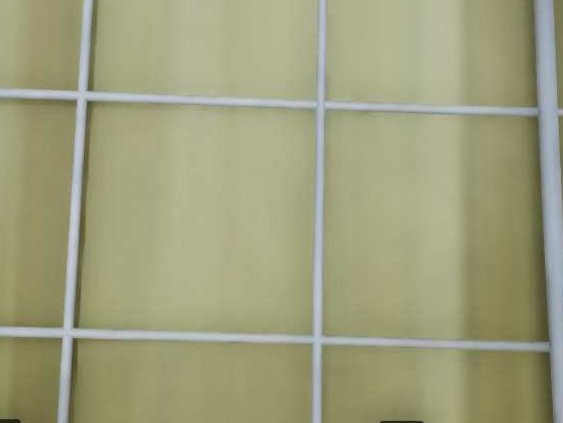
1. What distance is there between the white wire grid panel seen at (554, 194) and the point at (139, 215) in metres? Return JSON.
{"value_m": 0.084}
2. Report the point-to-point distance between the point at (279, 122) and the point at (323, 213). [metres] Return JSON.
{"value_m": 0.021}
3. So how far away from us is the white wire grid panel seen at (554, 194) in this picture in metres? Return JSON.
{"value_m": 0.134}
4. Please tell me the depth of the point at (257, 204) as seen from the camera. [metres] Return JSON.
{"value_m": 0.140}
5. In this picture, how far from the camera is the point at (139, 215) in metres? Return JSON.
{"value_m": 0.140}
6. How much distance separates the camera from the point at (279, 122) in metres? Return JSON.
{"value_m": 0.143}
